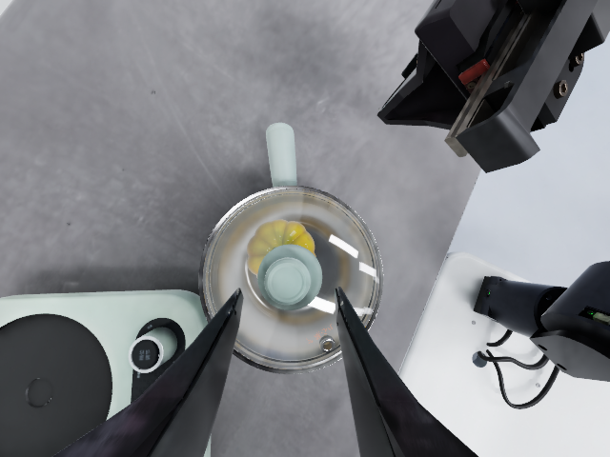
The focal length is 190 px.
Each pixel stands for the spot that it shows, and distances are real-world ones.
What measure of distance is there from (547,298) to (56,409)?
50.3 cm

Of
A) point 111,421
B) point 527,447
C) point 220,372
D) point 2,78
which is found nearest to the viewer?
point 111,421

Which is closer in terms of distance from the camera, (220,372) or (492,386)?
(220,372)

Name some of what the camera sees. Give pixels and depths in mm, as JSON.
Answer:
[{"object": "green cooking pot", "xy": [278, 159], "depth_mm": 199}]

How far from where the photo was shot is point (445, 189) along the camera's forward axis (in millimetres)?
271

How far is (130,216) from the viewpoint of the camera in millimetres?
265

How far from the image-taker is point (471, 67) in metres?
0.064

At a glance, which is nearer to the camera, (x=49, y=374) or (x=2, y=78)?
(x=49, y=374)

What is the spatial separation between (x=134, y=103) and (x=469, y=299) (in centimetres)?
55.4

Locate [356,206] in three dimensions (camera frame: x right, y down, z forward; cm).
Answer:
(7.3, -3.2, 26.8)

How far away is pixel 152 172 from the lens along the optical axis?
273 mm

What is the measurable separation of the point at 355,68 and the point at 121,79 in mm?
359

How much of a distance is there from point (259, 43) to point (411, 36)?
9.45 inches

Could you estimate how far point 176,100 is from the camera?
286 millimetres

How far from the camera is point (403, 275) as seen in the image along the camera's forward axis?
0.257 metres

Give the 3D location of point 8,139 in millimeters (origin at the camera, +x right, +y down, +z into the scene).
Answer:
(-436, -131, 278)

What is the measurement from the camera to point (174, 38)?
299 millimetres

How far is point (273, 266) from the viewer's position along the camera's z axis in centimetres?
12.4
